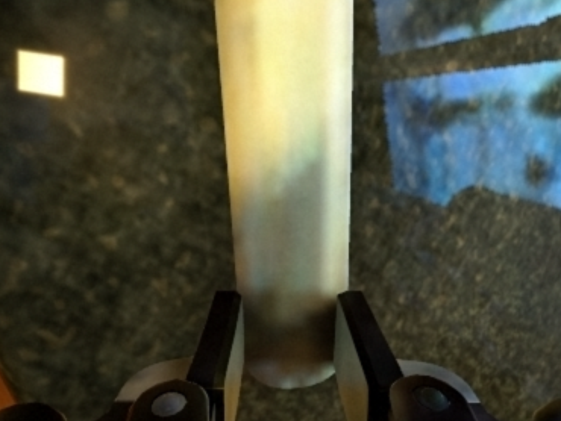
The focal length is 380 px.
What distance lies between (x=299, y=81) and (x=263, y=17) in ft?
0.05

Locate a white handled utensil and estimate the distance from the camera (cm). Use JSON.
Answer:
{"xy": [310, 111], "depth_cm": 8.1}

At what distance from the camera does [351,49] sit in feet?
0.27

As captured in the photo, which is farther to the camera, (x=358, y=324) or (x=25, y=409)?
(x=358, y=324)

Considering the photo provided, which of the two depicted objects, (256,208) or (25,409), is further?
(256,208)

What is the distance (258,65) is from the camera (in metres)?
0.08

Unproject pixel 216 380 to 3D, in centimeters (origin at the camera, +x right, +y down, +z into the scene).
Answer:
(-1.1, 2.9, 6.6)

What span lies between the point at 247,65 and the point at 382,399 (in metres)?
0.07

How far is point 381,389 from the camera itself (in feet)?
0.21

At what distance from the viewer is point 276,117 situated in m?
0.08

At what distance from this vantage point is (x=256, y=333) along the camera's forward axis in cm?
9.9

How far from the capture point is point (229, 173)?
8.8 centimetres

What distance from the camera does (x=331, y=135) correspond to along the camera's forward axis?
3.30 inches

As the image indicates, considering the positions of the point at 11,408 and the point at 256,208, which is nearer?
the point at 11,408

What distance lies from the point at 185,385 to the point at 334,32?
0.235 feet

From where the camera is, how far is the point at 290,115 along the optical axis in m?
0.08

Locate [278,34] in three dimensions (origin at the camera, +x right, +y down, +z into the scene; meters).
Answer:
(0.000, -0.036, 0.076)

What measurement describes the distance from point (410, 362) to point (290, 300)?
3.1 centimetres
